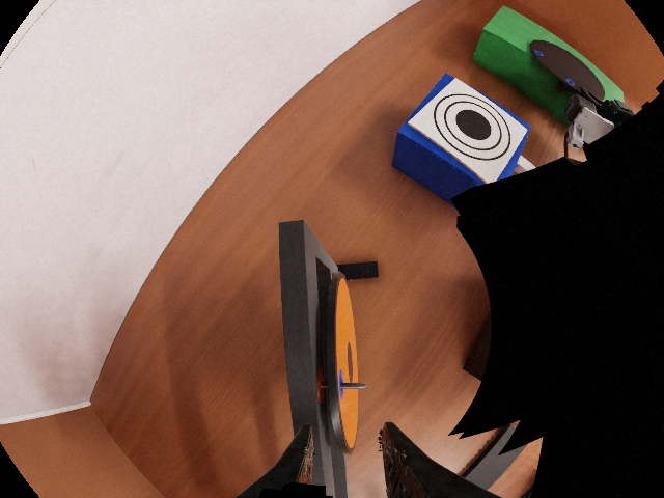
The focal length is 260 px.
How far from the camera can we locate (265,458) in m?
0.29

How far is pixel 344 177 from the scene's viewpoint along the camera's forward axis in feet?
1.19

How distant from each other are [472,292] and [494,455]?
0.25 metres

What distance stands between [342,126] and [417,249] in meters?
0.22

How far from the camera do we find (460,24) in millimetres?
417

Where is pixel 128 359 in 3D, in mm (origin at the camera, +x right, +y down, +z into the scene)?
(-367, 199, 348)

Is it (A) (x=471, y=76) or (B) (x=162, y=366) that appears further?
(A) (x=471, y=76)

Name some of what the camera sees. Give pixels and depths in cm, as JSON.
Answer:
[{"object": "white square slab", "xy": [461, 135], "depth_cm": 26.2}, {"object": "orange disc", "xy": [332, 325], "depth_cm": 13.8}, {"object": "blue box", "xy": [410, 150], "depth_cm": 29.4}]

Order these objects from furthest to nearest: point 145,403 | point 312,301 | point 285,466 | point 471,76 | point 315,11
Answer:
point 471,76 → point 145,403 → point 315,11 → point 312,301 → point 285,466

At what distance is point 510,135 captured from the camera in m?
0.26

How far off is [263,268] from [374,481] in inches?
13.80

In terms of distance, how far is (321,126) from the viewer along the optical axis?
386 mm

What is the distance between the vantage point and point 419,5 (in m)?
0.44

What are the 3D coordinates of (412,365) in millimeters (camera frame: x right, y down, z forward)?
(102, 148, 302)

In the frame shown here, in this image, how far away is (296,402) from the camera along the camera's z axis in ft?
0.40

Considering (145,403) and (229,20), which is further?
(145,403)

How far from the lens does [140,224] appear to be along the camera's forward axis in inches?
11.98

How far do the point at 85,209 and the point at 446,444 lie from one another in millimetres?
548
